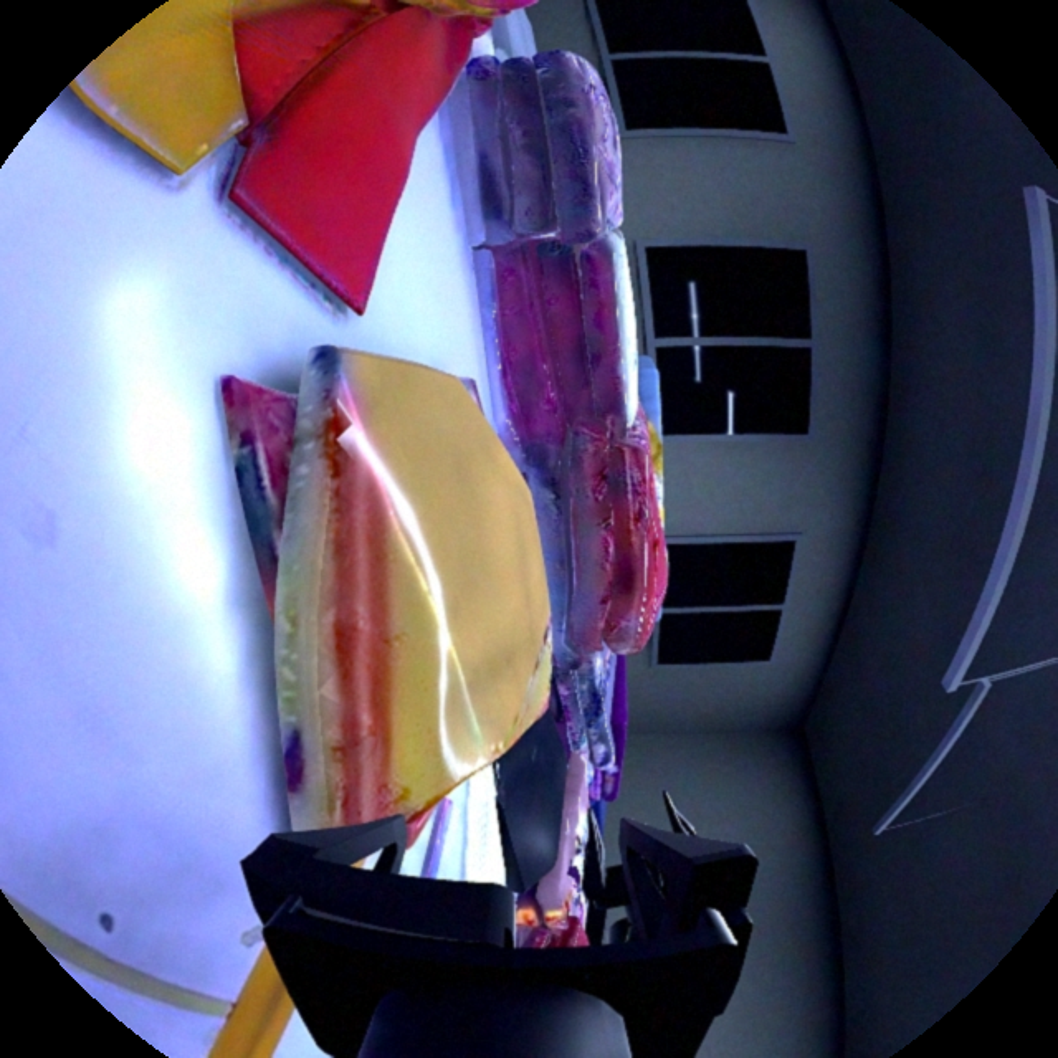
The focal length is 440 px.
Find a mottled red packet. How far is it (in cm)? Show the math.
Pixel: (586, 491)
Endpoints: (572, 533), (613, 533)
Size in pixels = 613 - 572 = 41 px
Real size ≈ 5.7 cm
Distance = focal length · real size / size in pixels = 440 · 5.7 / 41 = 61.2 cm
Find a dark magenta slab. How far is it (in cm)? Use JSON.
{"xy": [554, 253], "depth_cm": 45.9}
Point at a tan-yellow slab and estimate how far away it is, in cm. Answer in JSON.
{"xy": [400, 471], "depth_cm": 21.0}
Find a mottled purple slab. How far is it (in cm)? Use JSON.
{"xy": [587, 101], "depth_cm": 32.3}
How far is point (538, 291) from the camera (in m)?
0.52
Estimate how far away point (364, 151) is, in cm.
19.1
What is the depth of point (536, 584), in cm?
40.2
